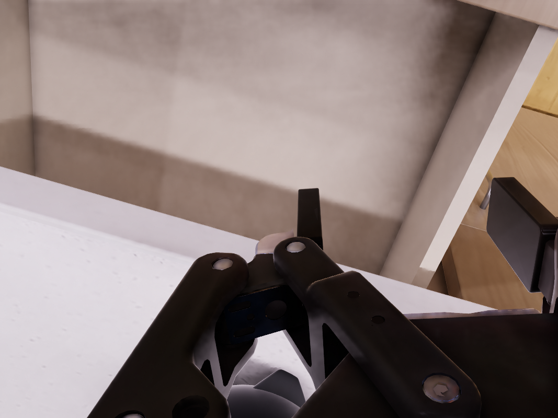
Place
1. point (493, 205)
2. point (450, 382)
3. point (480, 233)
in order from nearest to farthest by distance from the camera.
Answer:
point (450, 382) → point (493, 205) → point (480, 233)

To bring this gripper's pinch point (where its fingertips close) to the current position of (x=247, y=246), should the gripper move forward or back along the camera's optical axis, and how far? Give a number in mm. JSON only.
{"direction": "forward", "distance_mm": 138}

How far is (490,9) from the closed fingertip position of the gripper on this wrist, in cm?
12.8

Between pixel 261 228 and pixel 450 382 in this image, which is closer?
pixel 450 382

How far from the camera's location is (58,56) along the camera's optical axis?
16.21 inches

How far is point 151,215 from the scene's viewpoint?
31.3 centimetres

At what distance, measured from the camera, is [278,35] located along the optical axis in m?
0.371

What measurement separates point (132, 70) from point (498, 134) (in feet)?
0.957

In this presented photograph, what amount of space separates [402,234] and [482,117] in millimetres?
145

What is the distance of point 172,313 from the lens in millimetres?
101

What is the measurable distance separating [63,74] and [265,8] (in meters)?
0.187

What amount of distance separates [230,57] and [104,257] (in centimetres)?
18.9

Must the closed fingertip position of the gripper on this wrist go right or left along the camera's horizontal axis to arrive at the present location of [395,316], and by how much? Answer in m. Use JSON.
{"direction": "left", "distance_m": 0.022}

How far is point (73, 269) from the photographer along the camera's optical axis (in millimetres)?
304

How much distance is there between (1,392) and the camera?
0.384 m

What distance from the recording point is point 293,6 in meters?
0.359

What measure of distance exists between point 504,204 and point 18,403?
0.398m

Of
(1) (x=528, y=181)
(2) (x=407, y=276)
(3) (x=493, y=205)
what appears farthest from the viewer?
(1) (x=528, y=181)

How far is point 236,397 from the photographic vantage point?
0.285 meters

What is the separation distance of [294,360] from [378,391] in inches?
9.52

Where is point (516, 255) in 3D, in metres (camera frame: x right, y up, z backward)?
(0.071, -0.014, -0.141)

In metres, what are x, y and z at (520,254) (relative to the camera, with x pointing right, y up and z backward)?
(0.071, -0.013, -0.139)

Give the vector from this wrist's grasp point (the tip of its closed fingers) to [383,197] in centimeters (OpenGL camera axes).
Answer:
(5.0, 0.8, -25.6)

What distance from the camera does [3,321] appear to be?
0.341m

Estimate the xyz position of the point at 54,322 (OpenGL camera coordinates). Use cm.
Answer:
(-15.2, -7.7, -33.2)

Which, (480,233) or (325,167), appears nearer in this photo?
(325,167)

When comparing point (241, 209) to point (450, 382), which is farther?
point (241, 209)
